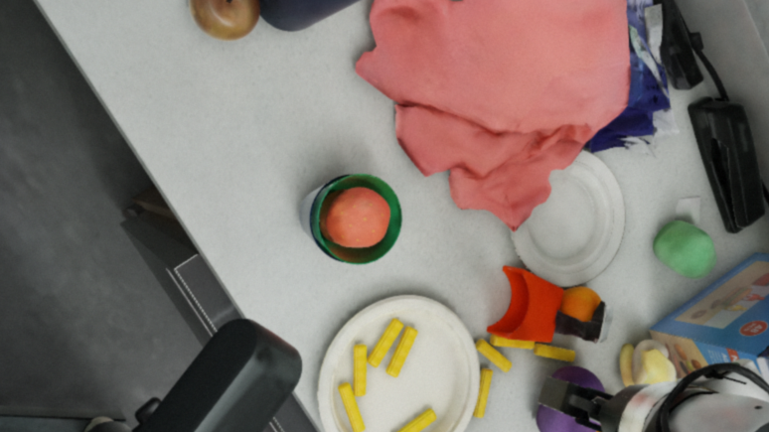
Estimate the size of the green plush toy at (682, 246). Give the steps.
True span ≈ 7.9 cm
Opposite edges: (659, 231), (714, 268)
Span in pixels = √((714 − 659)² + (268 − 231)²) = 66 px
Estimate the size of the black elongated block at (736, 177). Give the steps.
True span ≈ 16.1 cm
Opposite edges: (713, 98), (750, 225)
Span in pixels = √((750 − 713)² + (225 − 98)²) = 132 px
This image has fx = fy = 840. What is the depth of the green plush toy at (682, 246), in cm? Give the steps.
Depth = focal length × true span ÷ span in pixels = 840 × 7.9 ÷ 66 = 100.5 cm
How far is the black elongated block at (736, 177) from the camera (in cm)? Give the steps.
Depth = focal length × true span ÷ span in pixels = 840 × 16.1 ÷ 132 = 102.5 cm
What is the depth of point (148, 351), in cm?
159.0
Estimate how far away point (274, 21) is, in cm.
78.2
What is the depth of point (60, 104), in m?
1.519
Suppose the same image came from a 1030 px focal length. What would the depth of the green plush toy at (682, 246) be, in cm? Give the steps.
Depth = focal length × true span ÷ span in pixels = 1030 × 7.9 ÷ 66 = 123.3 cm
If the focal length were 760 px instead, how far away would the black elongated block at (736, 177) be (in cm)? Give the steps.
Depth = focal length × true span ÷ span in pixels = 760 × 16.1 ÷ 132 = 92.7 cm
